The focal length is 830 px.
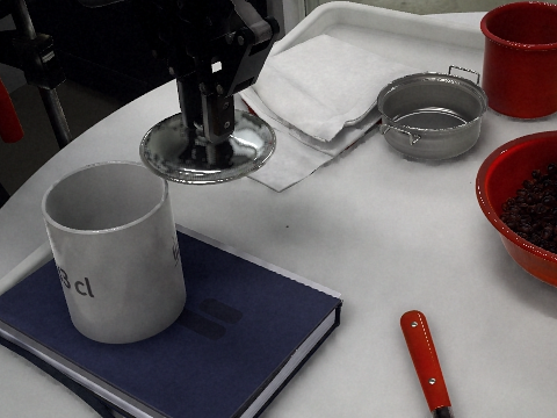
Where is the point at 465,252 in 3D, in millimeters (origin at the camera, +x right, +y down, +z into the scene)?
(146, 34, 643)

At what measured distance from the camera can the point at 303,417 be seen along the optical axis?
0.53m

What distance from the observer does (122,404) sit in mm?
539

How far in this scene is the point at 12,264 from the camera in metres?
0.68

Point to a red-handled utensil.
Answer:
[434, 391]

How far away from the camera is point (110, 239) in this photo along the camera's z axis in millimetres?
506

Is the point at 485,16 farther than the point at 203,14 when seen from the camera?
Yes

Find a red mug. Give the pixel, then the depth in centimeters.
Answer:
[530, 42], 80.7 centimeters

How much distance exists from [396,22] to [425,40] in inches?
1.51

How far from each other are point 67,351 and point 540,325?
1.067ft

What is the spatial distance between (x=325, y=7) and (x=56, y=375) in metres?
0.55

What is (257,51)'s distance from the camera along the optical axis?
19.04 inches

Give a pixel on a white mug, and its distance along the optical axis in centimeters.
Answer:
[92, 218], 58.3 centimeters

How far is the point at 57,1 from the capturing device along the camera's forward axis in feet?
7.21

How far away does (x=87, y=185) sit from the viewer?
1.865ft

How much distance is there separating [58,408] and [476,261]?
32.2 cm

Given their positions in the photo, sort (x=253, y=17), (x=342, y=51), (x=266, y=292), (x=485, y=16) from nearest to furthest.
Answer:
(x=253, y=17) < (x=266, y=292) < (x=485, y=16) < (x=342, y=51)

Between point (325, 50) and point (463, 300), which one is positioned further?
point (325, 50)

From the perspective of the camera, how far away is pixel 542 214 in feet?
2.09

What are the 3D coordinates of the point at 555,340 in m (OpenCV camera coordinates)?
(0.190, 0.091, 0.567)

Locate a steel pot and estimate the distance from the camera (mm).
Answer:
[446, 125], 776 mm
